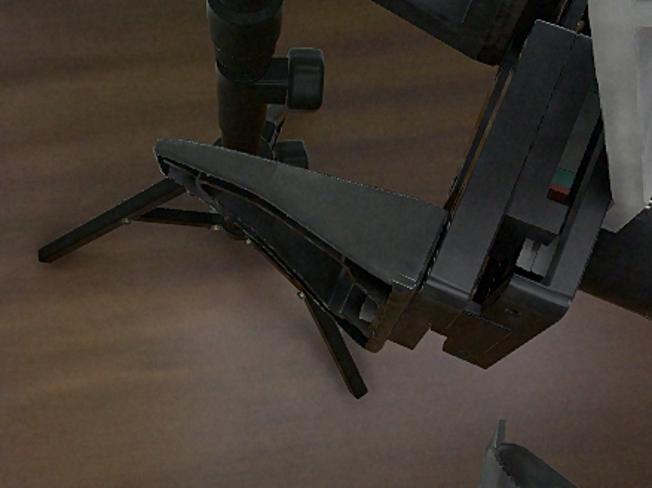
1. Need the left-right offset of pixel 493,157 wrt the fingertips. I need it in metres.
0.068 to the right
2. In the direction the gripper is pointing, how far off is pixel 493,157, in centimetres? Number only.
8.1
